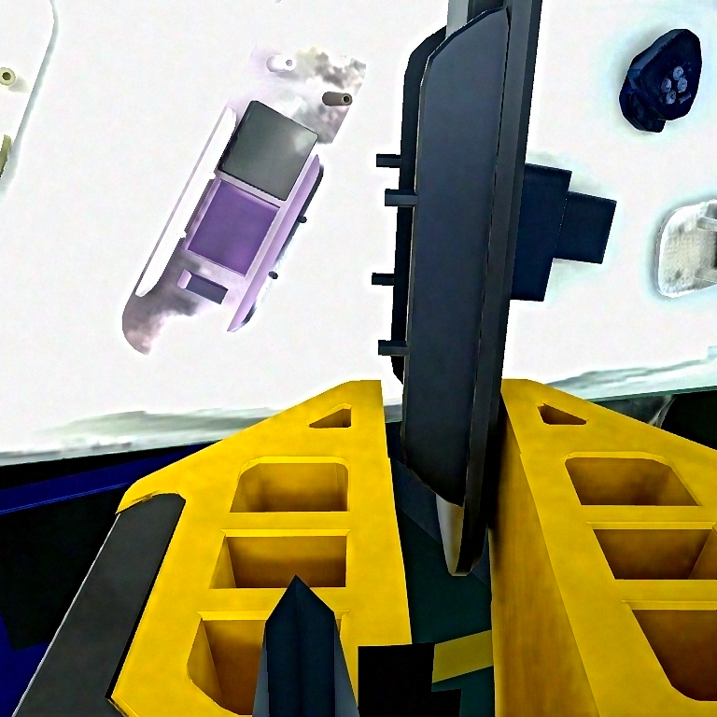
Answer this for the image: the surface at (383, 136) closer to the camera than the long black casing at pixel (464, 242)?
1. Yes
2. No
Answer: 2
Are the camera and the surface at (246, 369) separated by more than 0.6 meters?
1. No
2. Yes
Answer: 1
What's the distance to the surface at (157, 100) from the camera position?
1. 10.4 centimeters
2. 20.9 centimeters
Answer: 2
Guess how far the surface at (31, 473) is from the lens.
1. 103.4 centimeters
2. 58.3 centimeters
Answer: 1
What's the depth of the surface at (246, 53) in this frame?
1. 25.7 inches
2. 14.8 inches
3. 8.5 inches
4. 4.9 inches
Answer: 3
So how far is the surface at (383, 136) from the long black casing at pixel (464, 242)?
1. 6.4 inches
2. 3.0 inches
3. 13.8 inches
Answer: 1
